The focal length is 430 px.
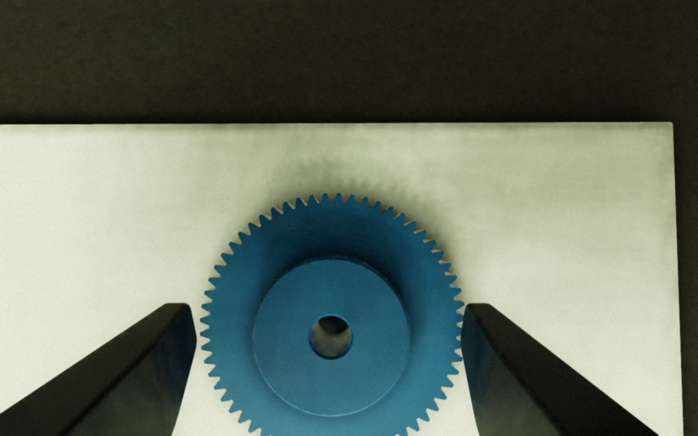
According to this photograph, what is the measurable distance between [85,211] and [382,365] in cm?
8.5

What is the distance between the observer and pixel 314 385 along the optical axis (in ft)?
0.29

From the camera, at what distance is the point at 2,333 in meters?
0.11

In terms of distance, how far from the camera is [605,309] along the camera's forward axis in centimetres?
10.9

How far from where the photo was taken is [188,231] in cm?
11.0

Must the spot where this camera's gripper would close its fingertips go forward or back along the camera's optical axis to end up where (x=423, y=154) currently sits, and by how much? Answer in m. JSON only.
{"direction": "forward", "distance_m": 0.029}

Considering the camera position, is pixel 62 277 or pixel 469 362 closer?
pixel 469 362

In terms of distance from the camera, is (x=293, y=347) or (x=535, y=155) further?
(x=535, y=155)

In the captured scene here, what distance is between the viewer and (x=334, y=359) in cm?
8.8

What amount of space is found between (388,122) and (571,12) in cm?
6.0

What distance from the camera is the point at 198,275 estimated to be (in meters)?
0.11

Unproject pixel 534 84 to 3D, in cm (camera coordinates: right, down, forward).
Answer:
(5.1, -3.7, 11.8)

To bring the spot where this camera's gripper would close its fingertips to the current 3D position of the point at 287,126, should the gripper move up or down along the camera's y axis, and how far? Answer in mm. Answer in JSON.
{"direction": "up", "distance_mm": 45}

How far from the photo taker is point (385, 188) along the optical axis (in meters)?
0.11

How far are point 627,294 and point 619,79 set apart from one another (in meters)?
0.06

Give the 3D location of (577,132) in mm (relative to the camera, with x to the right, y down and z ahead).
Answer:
(60, -22, 111)

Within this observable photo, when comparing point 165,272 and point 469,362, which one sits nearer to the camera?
point 469,362

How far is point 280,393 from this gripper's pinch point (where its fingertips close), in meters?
0.02

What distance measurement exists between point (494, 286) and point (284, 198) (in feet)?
0.19

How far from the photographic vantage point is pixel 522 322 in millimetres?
109

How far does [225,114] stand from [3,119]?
0.202ft

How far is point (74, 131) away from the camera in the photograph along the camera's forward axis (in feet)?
0.36

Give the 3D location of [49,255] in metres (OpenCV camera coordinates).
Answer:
(-0.078, 0.010, 0.110)

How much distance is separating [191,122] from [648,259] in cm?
12.7

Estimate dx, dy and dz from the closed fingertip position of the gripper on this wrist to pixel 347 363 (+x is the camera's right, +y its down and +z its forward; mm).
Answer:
(4, 10, 6)
